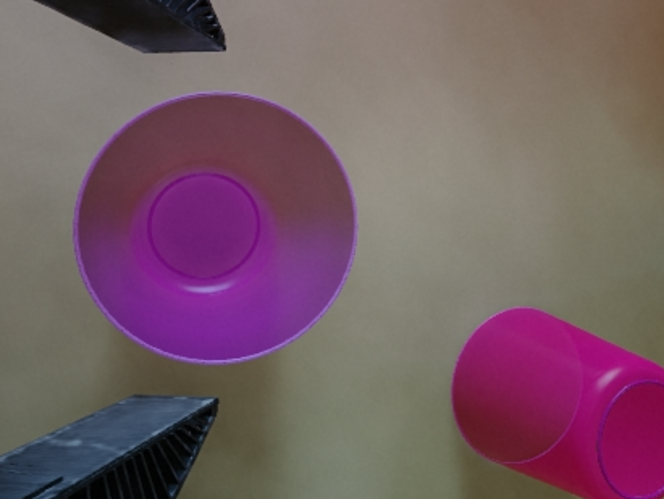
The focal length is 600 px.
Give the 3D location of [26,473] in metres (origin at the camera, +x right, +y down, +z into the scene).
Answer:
(-0.057, 0.042, 0.129)

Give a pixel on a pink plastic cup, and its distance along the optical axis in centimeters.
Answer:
(543, 394), 23.6 centimeters

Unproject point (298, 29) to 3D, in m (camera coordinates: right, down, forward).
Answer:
(-0.014, -0.099, 0.266)

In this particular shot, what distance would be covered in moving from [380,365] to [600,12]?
0.225 meters

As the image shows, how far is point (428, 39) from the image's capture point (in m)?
0.282

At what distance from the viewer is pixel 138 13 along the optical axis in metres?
0.148

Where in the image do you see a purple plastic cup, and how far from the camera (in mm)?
[197,213], 257 mm

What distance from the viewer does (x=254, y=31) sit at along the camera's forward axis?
0.856ft

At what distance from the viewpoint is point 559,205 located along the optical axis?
12.04 inches

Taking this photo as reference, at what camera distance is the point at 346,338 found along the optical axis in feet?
0.911

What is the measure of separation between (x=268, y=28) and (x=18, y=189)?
11.7 centimetres

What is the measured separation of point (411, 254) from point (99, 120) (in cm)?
14.4

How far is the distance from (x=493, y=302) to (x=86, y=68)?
8.21 inches

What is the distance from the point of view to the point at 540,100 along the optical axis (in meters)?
0.300

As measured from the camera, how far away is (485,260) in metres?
0.295

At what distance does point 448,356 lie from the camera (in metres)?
0.292
